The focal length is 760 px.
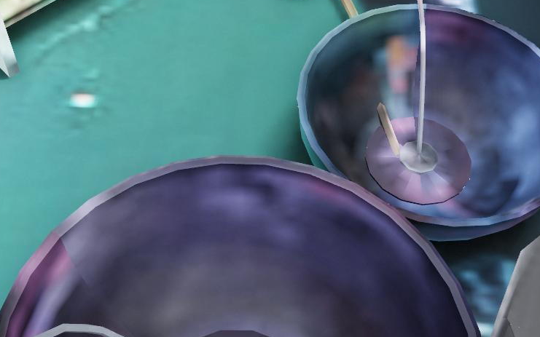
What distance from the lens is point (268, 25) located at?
27.1cm

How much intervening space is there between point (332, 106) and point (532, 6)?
0.325ft

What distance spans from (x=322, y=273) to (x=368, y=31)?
10.7 cm

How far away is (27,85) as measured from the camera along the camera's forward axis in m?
0.251

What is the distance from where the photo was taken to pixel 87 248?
13.9 centimetres

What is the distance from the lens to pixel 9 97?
9.76 inches

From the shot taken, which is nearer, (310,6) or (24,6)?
(24,6)

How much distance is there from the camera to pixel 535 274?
11.7 cm

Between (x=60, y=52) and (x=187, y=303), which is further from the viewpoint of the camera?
(x=60, y=52)

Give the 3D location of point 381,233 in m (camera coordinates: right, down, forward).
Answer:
(0.020, 0.012, 0.141)

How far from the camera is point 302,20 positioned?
0.273m

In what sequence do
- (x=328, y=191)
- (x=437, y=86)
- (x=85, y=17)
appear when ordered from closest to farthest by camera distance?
1. (x=328, y=191)
2. (x=437, y=86)
3. (x=85, y=17)

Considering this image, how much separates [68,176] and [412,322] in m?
0.129

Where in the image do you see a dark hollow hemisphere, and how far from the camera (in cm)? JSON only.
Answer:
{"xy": [484, 142], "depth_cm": 23.9}

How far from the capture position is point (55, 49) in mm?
260

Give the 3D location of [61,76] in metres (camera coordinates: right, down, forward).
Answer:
(-0.070, -0.031, 0.254)

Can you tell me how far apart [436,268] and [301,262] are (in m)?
0.030

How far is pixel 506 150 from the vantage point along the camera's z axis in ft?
0.765
